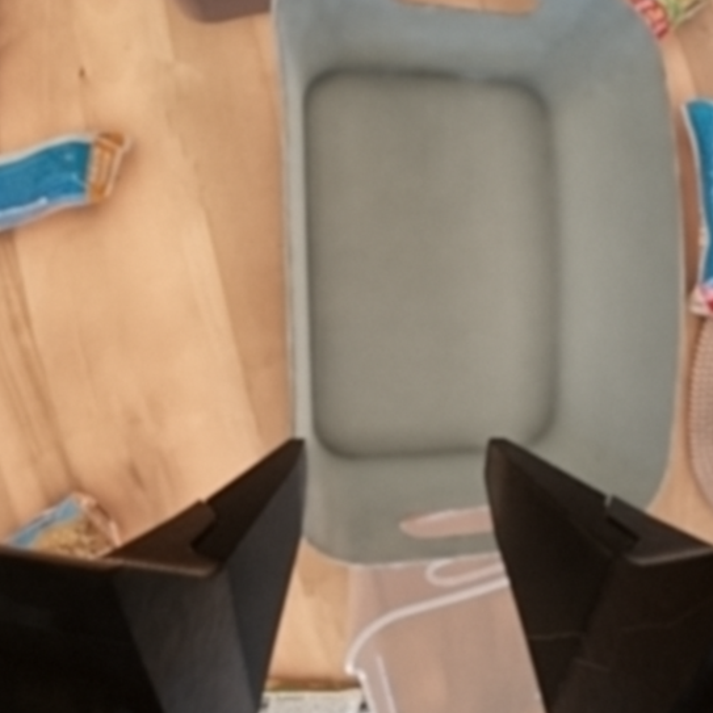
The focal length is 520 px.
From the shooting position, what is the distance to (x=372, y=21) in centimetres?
17.3

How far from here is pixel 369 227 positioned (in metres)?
0.222

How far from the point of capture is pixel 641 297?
0.176 m

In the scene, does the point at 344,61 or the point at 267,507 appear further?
the point at 344,61

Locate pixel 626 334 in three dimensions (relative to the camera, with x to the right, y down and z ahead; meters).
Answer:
(0.106, -0.009, 0.185)

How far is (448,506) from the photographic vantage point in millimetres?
189

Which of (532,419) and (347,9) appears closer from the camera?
(347,9)

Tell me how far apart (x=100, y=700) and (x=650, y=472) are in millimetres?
190

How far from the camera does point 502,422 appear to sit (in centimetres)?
24.0

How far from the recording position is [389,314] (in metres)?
0.228

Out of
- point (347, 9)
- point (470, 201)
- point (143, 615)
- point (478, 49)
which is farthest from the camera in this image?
point (470, 201)

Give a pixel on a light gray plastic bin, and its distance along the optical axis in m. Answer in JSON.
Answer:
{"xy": [447, 277], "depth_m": 0.228}

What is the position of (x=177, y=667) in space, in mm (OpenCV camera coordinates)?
(-17, 30, 41)

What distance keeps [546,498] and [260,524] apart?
0.141 ft

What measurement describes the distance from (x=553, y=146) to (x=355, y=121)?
94 millimetres

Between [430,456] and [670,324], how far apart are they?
120 millimetres

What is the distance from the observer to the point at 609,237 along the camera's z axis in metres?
0.191

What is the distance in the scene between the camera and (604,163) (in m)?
0.188
